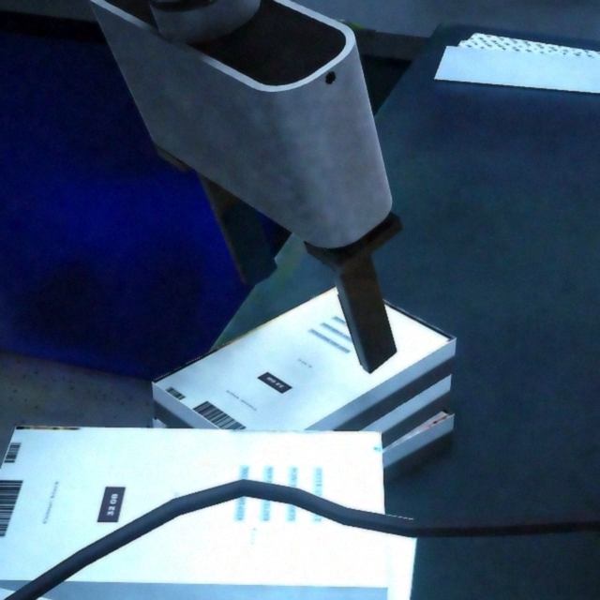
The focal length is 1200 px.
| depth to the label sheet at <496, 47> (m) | 1.29 |
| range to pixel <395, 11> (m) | 1.47 |
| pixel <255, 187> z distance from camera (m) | 0.54 |
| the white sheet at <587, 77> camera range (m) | 1.22 |
